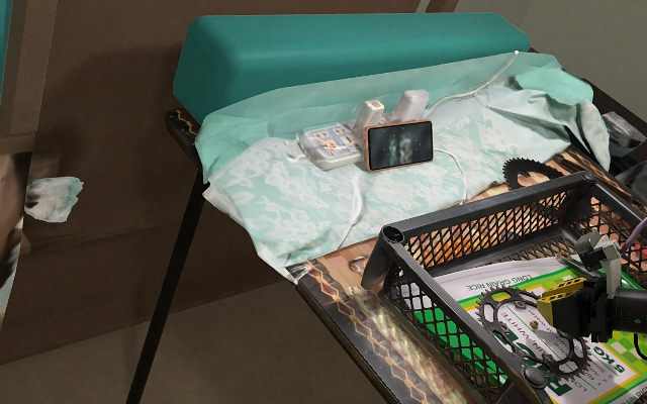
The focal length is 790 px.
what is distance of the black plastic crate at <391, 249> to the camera 97.7 centimeters
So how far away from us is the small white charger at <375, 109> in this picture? 128.1 centimeters
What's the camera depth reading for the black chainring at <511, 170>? 146.1 centimeters
